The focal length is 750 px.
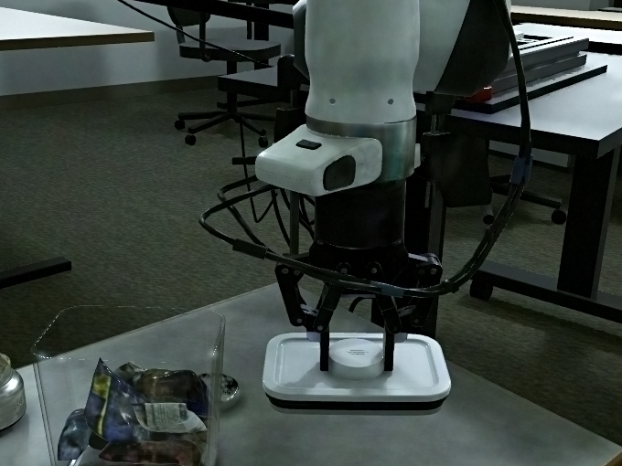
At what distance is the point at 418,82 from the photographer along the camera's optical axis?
638 mm

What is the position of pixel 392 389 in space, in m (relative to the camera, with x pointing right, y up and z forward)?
(0.068, -0.131, 0.630)

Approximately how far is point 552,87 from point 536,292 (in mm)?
1034

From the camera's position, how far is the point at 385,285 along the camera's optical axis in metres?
0.576

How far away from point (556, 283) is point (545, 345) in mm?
203

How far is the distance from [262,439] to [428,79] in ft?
1.318

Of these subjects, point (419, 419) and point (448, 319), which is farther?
point (448, 319)

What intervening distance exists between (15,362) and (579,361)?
134.9cm

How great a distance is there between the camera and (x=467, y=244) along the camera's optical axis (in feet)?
8.430

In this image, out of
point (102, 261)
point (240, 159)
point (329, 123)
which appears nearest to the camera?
point (329, 123)

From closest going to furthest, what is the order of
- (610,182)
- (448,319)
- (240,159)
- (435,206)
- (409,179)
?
(240,159), (435,206), (409,179), (610,182), (448,319)

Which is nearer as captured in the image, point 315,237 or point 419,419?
point 315,237

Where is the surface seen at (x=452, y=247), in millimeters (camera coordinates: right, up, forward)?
(479, -48, 2542)

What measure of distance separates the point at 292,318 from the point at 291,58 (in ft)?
1.651

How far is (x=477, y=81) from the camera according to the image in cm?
62.6

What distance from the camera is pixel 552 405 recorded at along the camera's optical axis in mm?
1654

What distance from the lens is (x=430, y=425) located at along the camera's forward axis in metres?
0.810

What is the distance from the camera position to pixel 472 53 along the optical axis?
23.98 inches

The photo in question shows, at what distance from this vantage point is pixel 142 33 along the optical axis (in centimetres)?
173.2

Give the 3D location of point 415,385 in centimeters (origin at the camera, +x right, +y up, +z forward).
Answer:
(8.9, -12.9, 64.1)

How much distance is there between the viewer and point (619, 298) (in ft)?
6.389

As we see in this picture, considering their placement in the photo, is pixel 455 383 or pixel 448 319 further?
pixel 448 319

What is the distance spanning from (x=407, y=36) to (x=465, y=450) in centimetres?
44.0
